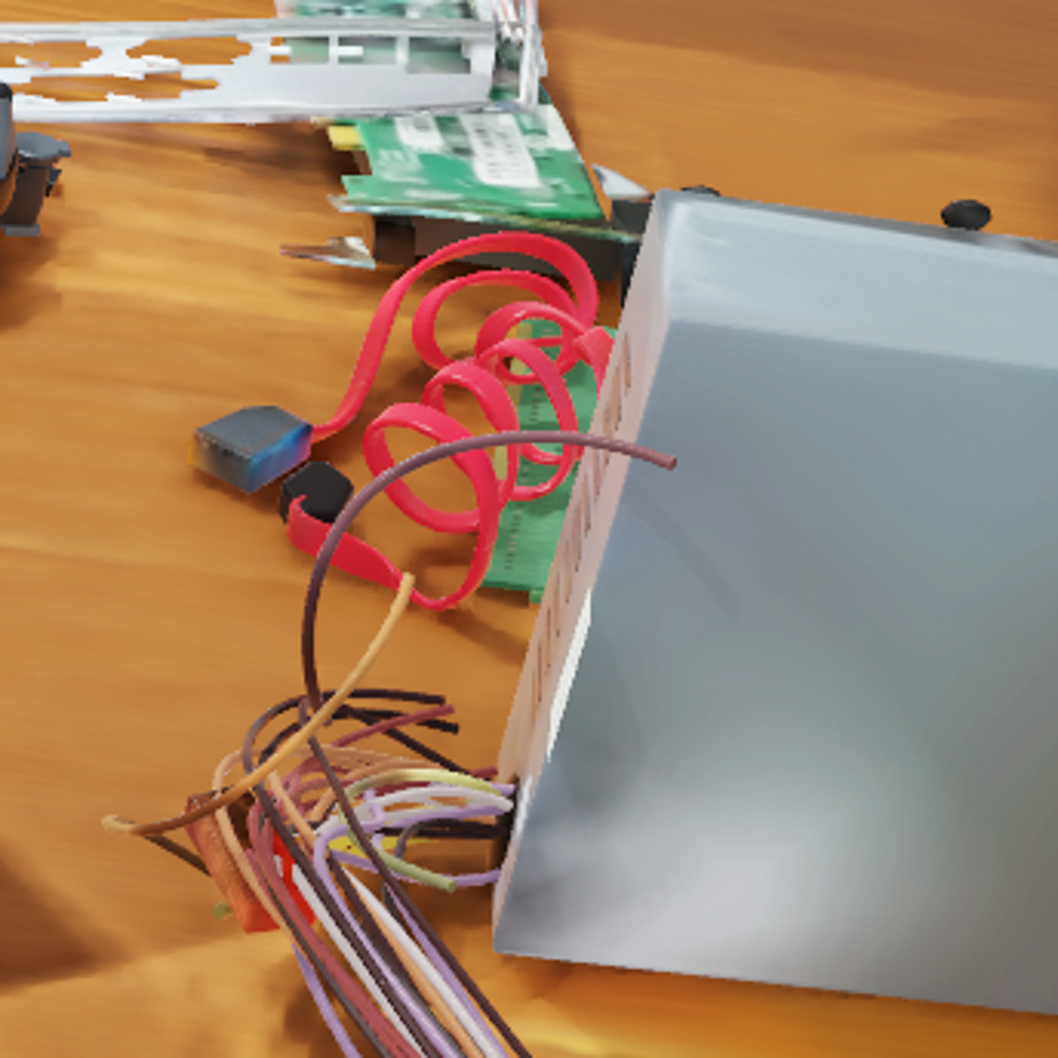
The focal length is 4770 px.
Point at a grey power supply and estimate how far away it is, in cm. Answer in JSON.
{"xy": [831, 739], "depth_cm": 95.2}
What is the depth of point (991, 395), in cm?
91.0
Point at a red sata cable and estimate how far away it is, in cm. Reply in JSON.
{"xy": [425, 413], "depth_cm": 108.7}
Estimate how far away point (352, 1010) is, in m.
0.852
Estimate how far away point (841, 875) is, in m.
0.971
